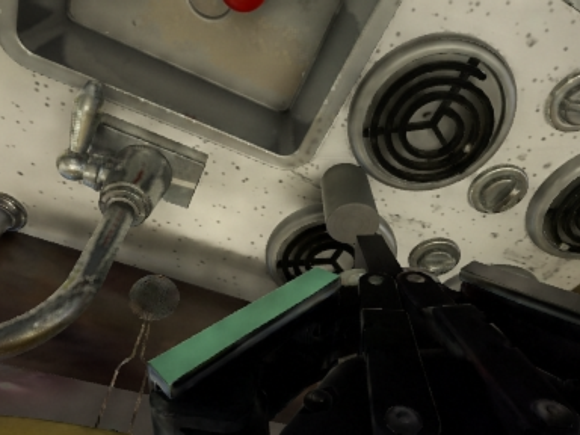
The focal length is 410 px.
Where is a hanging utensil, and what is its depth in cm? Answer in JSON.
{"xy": [163, 296], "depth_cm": 35.1}
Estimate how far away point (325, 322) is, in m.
0.116
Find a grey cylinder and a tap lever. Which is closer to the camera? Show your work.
Grey cylinder: pixel (342, 192), depth ≈ 33.3 cm
Tap lever: pixel (89, 100), depth ≈ 29.4 cm
Comparison: 29.4 < 33.3
Answer: tap lever
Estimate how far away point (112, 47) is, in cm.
35.2
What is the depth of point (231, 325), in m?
0.097
